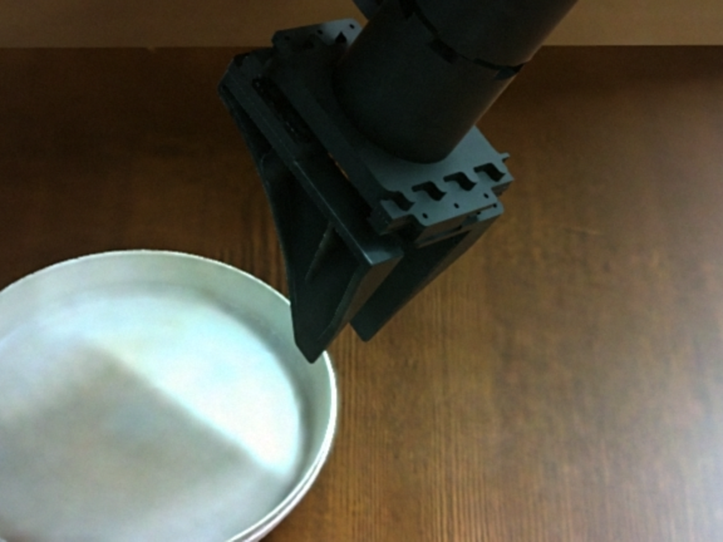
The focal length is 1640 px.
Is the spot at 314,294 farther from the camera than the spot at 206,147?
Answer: No
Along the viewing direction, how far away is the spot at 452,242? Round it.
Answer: ~67 centimeters
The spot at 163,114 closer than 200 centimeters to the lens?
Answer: Yes
